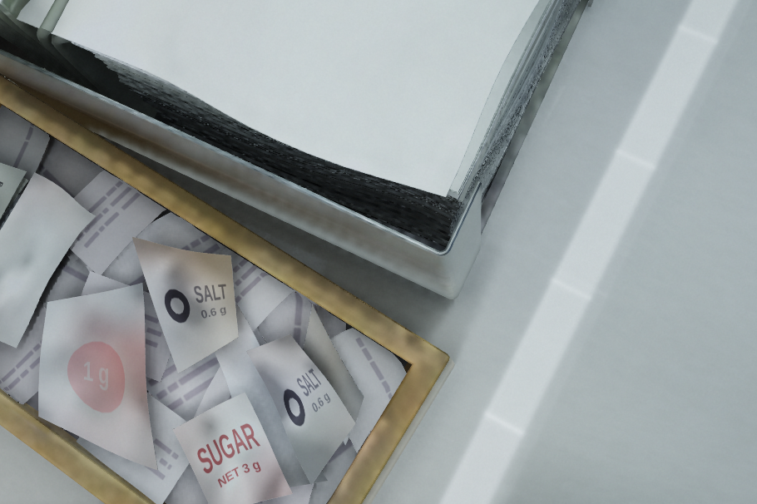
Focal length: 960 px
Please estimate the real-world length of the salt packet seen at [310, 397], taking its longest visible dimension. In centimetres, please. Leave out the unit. 3.5
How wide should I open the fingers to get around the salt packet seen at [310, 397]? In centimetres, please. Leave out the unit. 1.7
